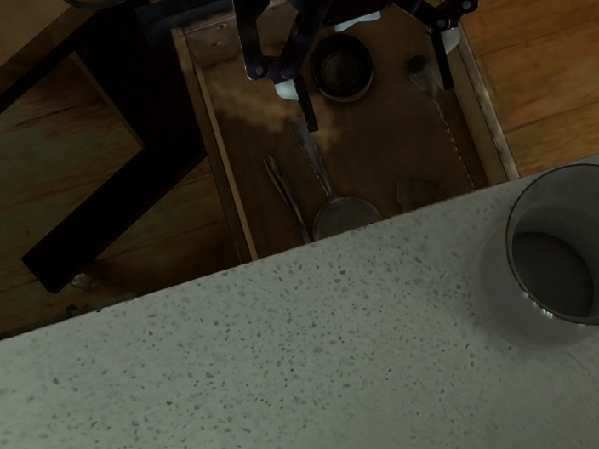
- What is the direct line distance between the strainer near [282, 180] and the bar spoon near [425, 78]? Measure in millimeters. Number only.
= 182
- How far from the spot at [338, 128] is the black basket near [345, 43]? Measure in millimeters. Number only.
= 89
- Please compute the straight-line distance between the spot at [89, 381] and the spot at [220, 403]. Measure in millimeters. Number only.
= 88
- Compared with the spot at [338, 128], is the spot at [243, 2] closer to the camera? Answer yes or no.
= yes
- Is the strainer near [282, 180] less than 390 mm away from where the picture was taken? Answer yes or no.
= no
- As seen in the photo, which lies farther from the camera: the spot at [499, 2] or the black basket near [345, 43]?
= spot at [499, 2]
- Depth to the spot at [173, 197], please. Measure in millimeters. Number only.
= 1601
